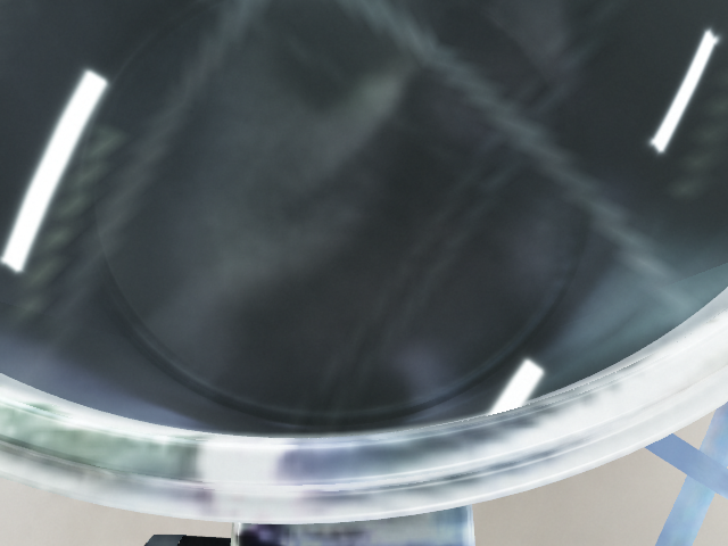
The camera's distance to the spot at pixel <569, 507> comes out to 167 mm.
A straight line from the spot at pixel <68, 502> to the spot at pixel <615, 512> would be 187 mm long.
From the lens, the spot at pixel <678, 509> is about 166 mm away.
